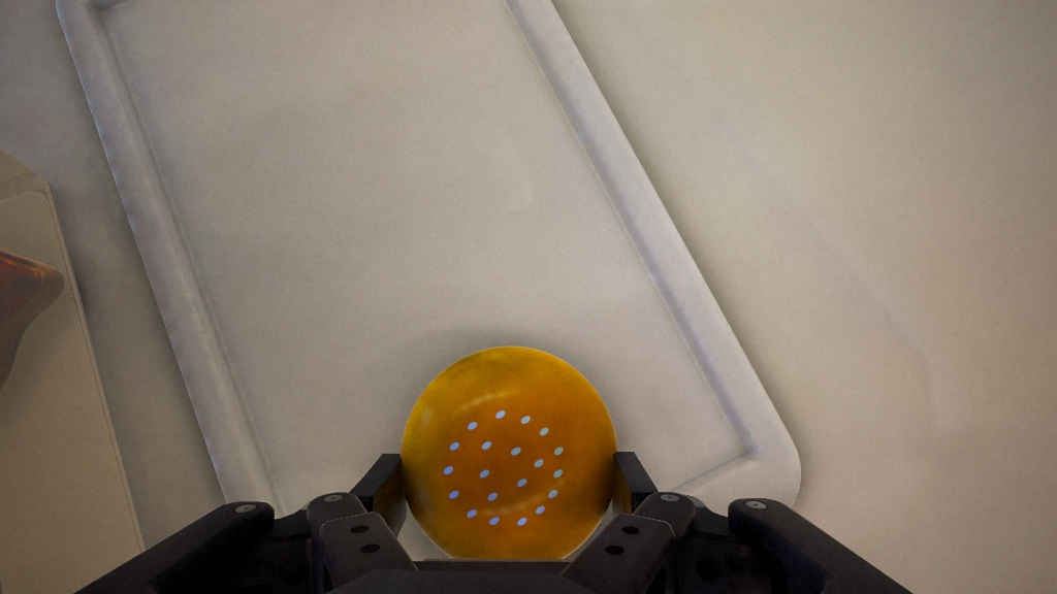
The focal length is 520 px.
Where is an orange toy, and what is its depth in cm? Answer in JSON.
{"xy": [500, 466], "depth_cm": 15.5}
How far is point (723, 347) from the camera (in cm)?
19.4
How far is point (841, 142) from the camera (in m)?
0.218
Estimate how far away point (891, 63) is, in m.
0.224
